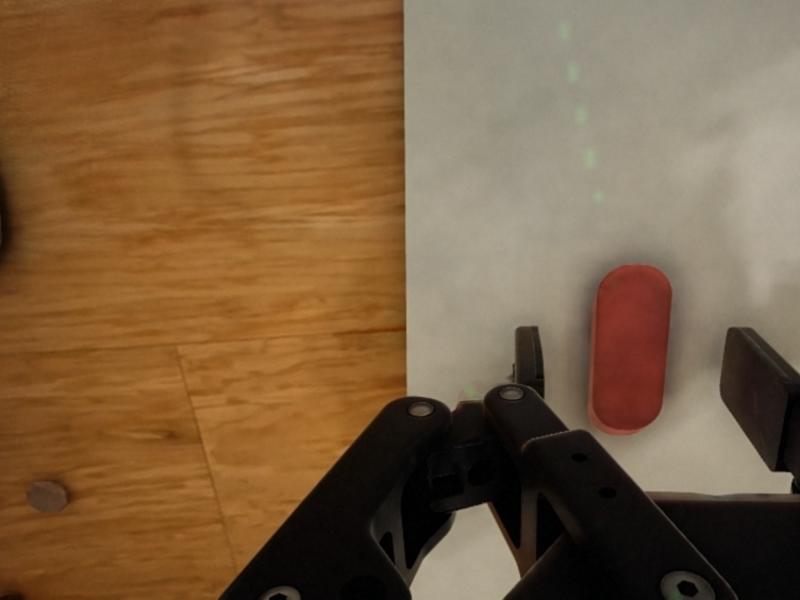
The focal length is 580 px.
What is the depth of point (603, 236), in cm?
16.9
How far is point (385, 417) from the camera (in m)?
0.112
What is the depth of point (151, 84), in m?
0.191
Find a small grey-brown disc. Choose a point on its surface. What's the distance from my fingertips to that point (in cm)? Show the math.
Where the fingertips would meet: at (626, 355), depth ≈ 16.7 cm
Small grey-brown disc: at (52, 493), depth ≈ 24.2 cm
Forward = object depth − fingertip depth = 24.2 − 16.7 = 7.5 cm
Right of the fingertips ≈ -22.1 cm
Down from the fingertips ≈ 6.5 cm
Distance = √(forward² + right² + down²) = √(7.5² + (-22.1)² + 6.5²) = 24.2 cm
